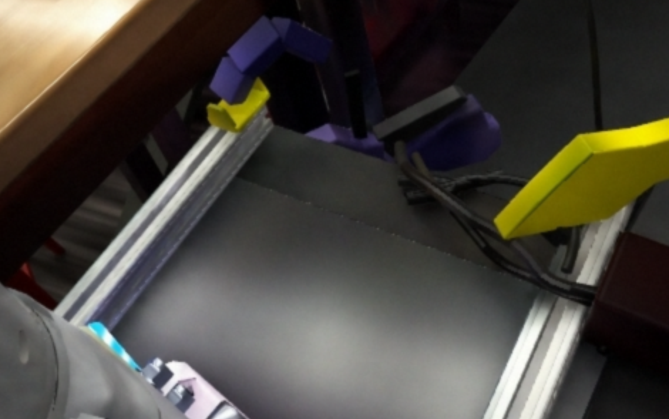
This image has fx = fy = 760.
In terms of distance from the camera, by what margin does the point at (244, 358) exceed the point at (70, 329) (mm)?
139 millimeters
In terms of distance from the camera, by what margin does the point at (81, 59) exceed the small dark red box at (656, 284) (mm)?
202 millimeters
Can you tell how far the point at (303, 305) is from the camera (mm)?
455 millimeters
